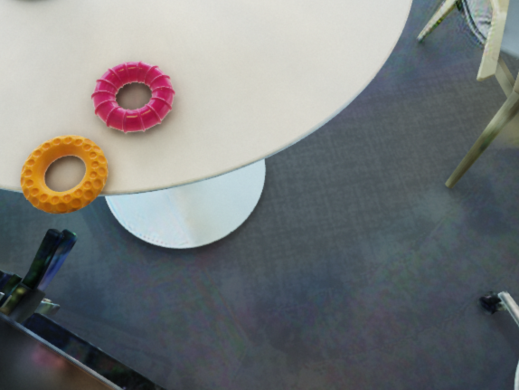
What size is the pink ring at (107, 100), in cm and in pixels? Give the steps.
Actual size ≈ 9.2 cm
Opposite edges: (95, 84), (171, 108)
Size in the image = √((171 − 95)² + (108 − 84)²) = 80 px
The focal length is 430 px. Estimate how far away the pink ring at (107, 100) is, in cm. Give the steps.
Depth = focal length × actual size ÷ size in the image = 430 × 9.2 ÷ 80 = 49.4 cm
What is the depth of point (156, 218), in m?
1.508
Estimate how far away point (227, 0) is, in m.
0.611
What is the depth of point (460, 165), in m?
1.607
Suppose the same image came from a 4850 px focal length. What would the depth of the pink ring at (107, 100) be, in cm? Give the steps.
Depth = focal length × actual size ÷ size in the image = 4850 × 9.2 ÷ 80 = 557.8 cm
